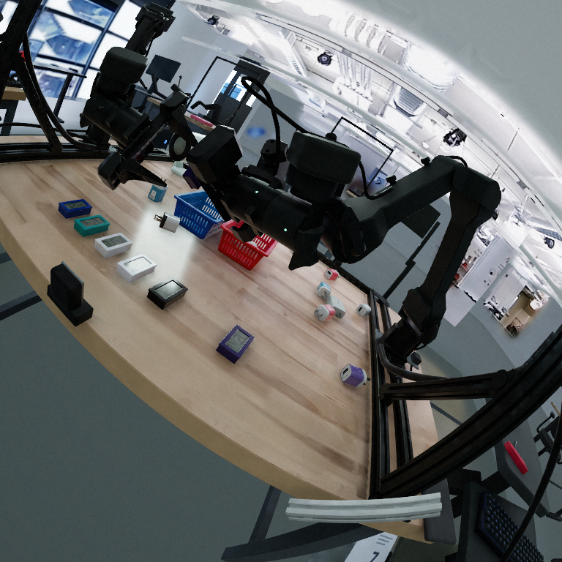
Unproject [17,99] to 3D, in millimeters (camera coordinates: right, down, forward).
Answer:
(-1248, -860, 738)

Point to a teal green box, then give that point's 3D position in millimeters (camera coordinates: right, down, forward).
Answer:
(83, 227), at (-302, -81, 360)

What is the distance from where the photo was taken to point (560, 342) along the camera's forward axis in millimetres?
168

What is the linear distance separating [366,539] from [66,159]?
4.638 feet

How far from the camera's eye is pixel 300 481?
0.858 feet

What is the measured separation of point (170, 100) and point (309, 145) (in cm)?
27.8

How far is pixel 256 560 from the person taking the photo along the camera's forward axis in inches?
20.19

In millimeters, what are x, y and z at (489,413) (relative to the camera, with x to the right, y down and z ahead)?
(204, 130, 206)

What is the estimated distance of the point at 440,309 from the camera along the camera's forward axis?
48.2 centimetres

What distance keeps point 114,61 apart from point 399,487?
65.8 centimetres

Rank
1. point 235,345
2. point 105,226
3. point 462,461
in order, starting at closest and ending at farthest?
point 462,461, point 235,345, point 105,226

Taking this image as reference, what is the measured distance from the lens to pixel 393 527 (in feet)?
0.87

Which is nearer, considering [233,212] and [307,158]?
[307,158]

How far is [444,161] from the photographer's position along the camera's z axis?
0.33m

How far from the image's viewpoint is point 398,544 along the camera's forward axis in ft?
1.78

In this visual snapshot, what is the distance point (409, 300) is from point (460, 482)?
48.6 cm

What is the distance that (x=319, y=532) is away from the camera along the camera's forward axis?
1.335 feet

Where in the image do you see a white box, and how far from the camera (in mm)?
[107,249], 359 mm

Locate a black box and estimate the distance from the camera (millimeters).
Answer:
[173,287], 387 millimeters

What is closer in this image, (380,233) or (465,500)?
(380,233)
